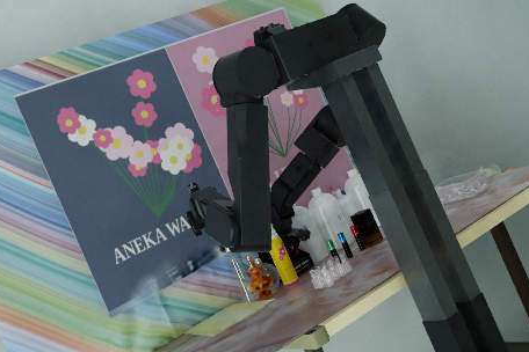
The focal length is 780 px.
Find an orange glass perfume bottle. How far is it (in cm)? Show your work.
Location: (260, 281)
Endpoints: (259, 266), (259, 299)
Span in the image = 299 - 266 = 33 px
Actual span: about 9.9 cm
Distance = focal length * actual span / span in the image = 780 * 9.9 / 33 = 234.0 cm
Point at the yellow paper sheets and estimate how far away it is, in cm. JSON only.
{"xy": [237, 312], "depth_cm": 222.9}
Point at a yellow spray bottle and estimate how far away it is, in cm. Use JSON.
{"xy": [283, 270], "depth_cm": 227.6}
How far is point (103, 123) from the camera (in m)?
2.299
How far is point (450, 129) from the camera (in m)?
3.019
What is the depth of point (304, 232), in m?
2.317
